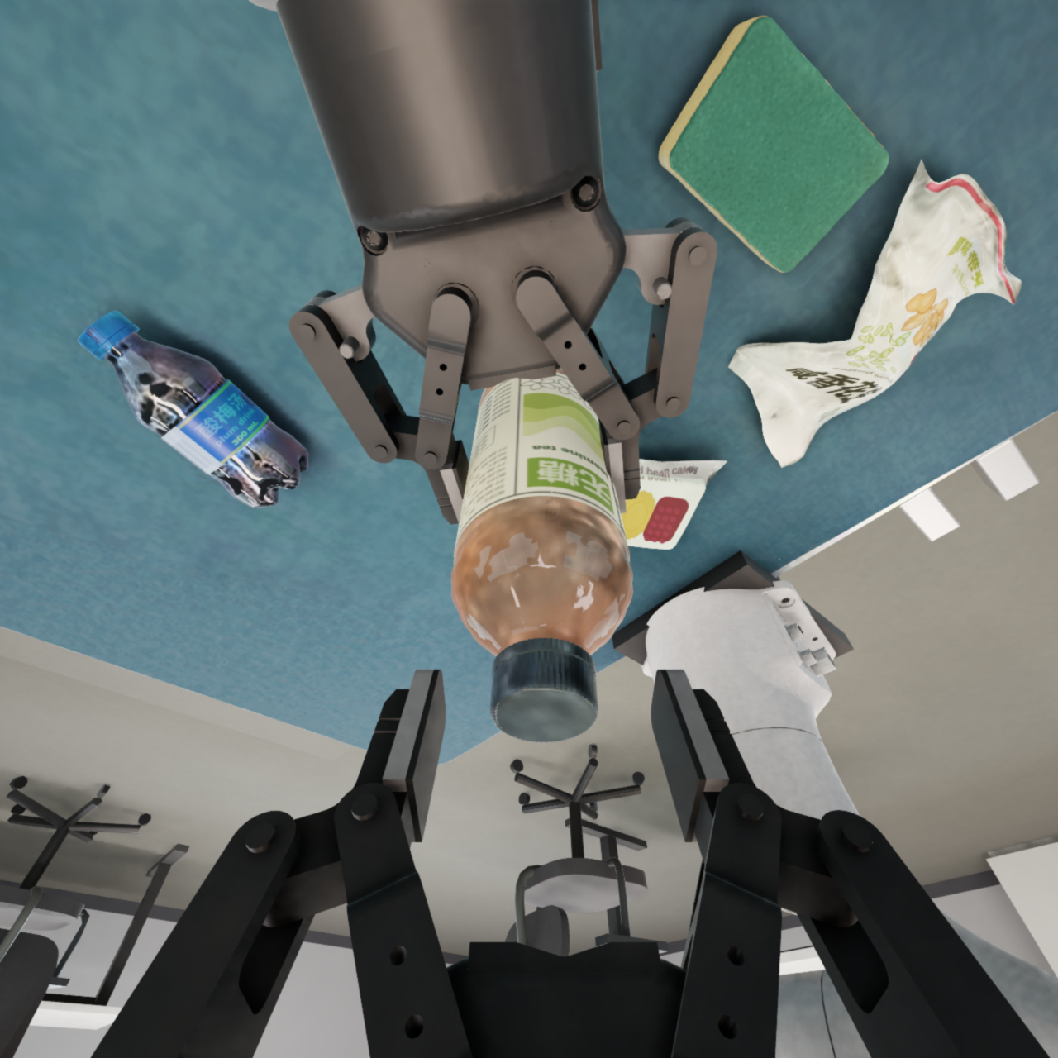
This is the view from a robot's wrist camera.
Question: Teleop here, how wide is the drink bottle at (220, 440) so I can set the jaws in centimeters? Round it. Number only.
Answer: 6

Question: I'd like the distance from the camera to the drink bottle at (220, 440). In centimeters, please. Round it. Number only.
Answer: 34

